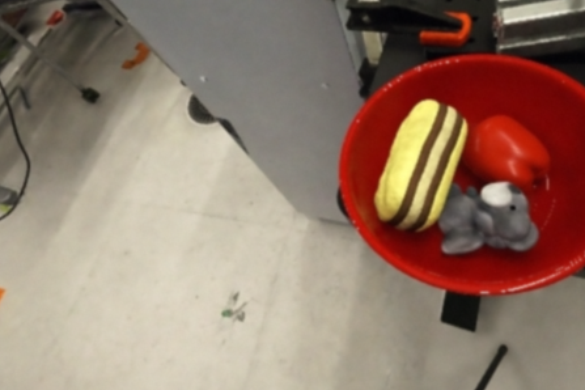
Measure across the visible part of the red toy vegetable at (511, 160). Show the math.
Physical size ≈ 4.8 cm
Endpoints: (473, 129), (535, 179)
Size in the image = √((535 − 473)² + (179 − 129)²) = 80 px
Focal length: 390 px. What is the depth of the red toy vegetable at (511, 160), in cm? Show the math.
Depth = focal length × physical size / size in the image = 390 × 4.8 / 80 = 23.4 cm
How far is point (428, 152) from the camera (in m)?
0.23
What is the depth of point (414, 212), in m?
0.22
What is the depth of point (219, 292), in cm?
104.6
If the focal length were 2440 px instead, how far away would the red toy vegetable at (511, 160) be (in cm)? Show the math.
Depth = focal length × physical size / size in the image = 2440 × 4.8 / 80 = 146.4 cm
